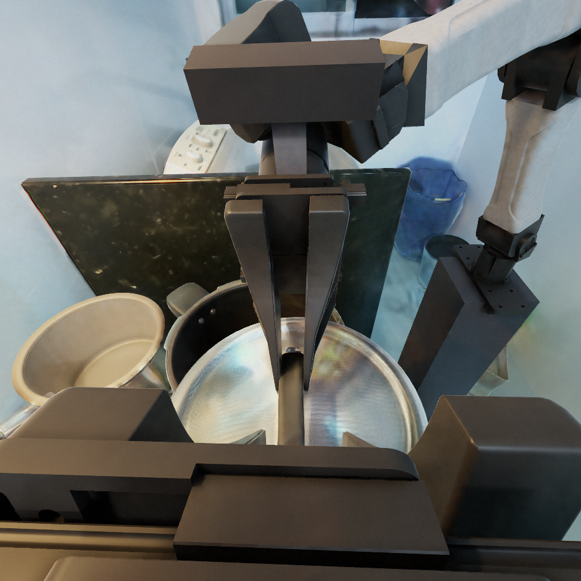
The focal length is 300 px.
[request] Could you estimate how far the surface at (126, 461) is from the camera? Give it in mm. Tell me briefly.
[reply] The surface at (126, 461) appears at a camera distance of 39 mm.
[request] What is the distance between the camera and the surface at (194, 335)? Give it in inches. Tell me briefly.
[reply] Relative to the camera, the surface at (194, 335) sits at a depth of 16.4 in.
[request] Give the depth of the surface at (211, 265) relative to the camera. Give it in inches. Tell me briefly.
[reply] The distance between the lens and the surface at (211, 265) is 26.8 in.
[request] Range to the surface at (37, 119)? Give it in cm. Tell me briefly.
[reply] The distance between the lens and the surface at (37, 119) is 58.6 cm.
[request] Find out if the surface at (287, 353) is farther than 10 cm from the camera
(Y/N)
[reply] Y
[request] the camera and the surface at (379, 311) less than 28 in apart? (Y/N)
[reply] N
